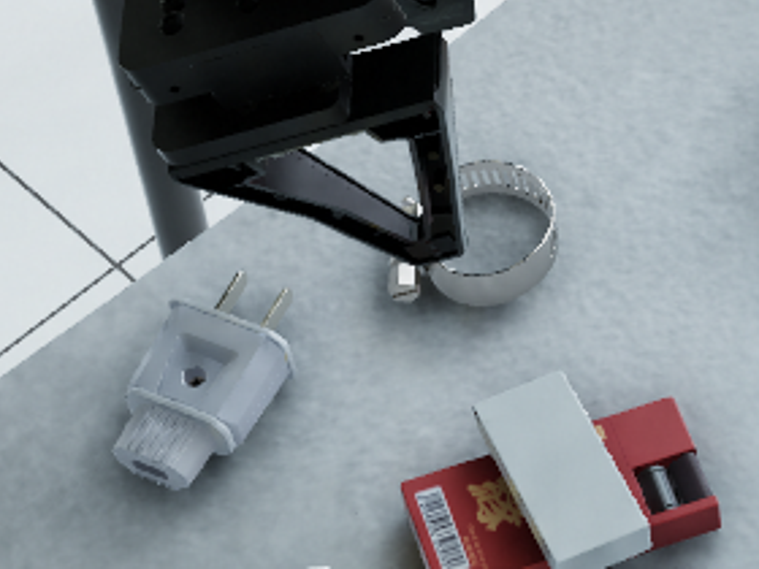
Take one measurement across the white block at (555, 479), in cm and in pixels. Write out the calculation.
Actual size ~ 2.5 cm
Edge pixels: (515, 500), (607, 452)
Size in pixels = sqrt((607 - 515)**2 + (500 - 452)**2) = 104 px
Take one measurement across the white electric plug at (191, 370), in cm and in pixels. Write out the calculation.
Actual size ~ 3.1 cm
Edge pixels: (149, 350), (265, 406)
Size in pixels = sqrt((265 - 149)**2 + (406 - 350)**2) = 129 px
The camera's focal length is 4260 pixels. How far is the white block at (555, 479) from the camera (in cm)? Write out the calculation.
Depth = focal length * actual size / size in pixels = 4260 * 2.5 / 104 = 102.4 cm
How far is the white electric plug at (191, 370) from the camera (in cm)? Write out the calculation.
Depth = focal length * actual size / size in pixels = 4260 * 3.1 / 129 = 102.4 cm
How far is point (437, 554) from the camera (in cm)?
99.9
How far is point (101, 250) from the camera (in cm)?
178.5
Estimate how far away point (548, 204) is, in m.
1.068
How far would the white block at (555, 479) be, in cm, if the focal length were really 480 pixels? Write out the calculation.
Depth = focal length * actual size / size in pixels = 480 * 2.5 / 104 = 11.5 cm
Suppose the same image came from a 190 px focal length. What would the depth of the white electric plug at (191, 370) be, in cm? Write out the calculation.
Depth = focal length * actual size / size in pixels = 190 * 3.1 / 129 = 4.6 cm
